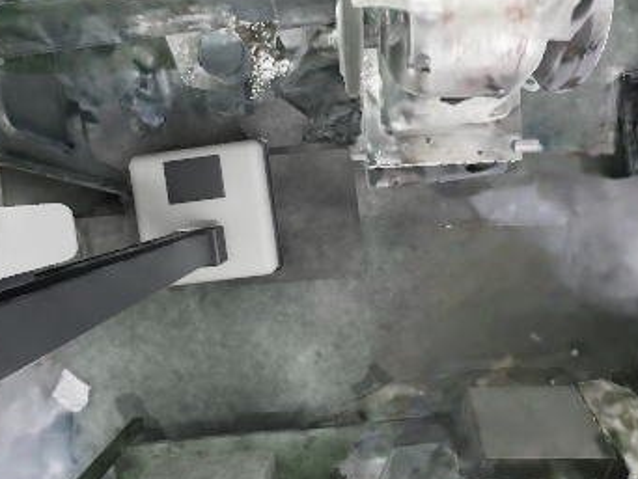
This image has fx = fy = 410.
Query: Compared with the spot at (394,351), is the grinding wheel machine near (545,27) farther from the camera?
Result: No.
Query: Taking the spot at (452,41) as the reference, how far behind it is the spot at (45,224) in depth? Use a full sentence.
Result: The additional distance from the camera to the spot at (45,224), beyond the spot at (452,41), is 0.25 metres.
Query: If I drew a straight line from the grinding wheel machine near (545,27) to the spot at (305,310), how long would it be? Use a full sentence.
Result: The direct distance between the grinding wheel machine near (545,27) and the spot at (305,310) works out to 1.40 metres.
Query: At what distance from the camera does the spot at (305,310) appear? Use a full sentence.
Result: The camera is separated from the spot at (305,310) by 1.66 metres.
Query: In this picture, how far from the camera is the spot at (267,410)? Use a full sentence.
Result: The spot at (267,410) sits 1.74 metres from the camera.
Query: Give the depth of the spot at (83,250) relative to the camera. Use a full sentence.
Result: Measured from the camera, the spot at (83,250) is 1.68 metres away.
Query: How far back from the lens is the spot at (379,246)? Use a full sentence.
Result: The spot at (379,246) sits 1.60 metres from the camera.
